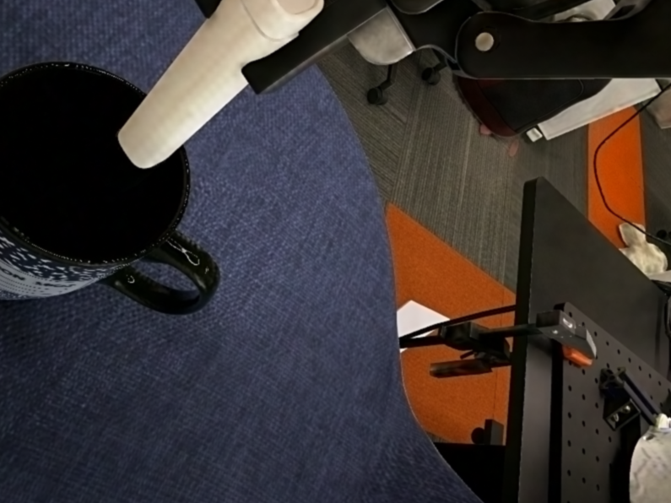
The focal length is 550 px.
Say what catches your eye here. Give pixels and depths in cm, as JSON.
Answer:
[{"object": "white marker", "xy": [227, 39], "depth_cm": 12.8}, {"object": "black speckled mug", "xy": [14, 187], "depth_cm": 32.1}]

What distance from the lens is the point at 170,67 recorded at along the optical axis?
152mm

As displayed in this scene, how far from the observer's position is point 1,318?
32.5cm

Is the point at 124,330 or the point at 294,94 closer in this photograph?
the point at 124,330

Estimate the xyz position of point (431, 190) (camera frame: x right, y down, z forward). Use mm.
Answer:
(327, -208, 1877)

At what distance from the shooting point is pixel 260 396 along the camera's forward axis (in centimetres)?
42.5

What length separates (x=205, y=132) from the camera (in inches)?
17.60

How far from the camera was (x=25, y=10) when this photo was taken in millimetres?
375

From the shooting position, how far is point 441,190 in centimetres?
191.5

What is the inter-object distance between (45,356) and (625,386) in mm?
513

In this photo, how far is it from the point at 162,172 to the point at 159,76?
8.08 inches

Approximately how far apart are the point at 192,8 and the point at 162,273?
9.29 inches

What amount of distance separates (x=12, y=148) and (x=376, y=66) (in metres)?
1.690

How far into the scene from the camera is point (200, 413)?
0.392 metres

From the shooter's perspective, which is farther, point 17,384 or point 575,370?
point 575,370

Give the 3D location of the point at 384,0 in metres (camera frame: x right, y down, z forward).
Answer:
(0.011, -0.057, 0.123)

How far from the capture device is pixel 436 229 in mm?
1844

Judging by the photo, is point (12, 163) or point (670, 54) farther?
point (12, 163)
